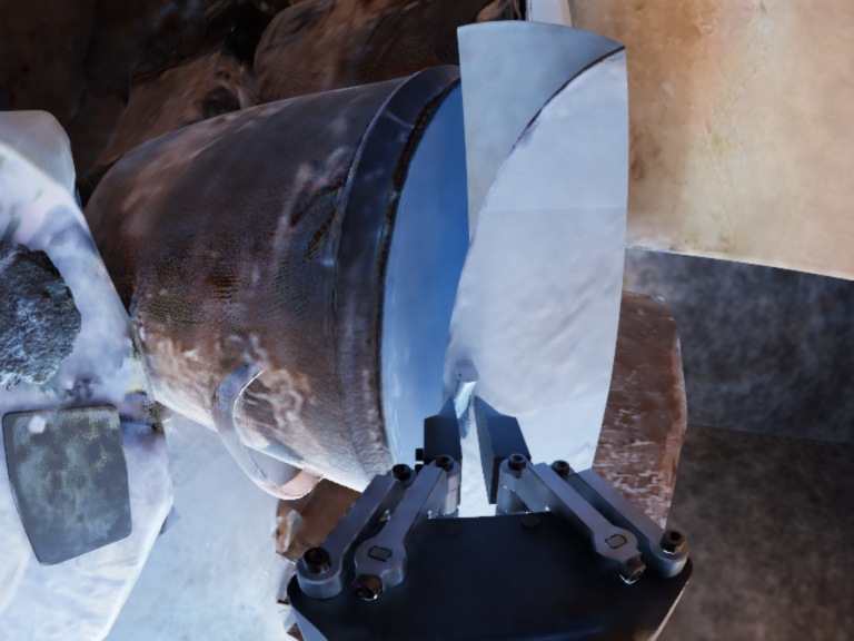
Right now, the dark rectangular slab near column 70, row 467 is 0.346 m from the gripper tips.
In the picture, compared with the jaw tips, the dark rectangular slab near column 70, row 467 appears lower.
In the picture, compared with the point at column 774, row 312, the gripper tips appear lower.
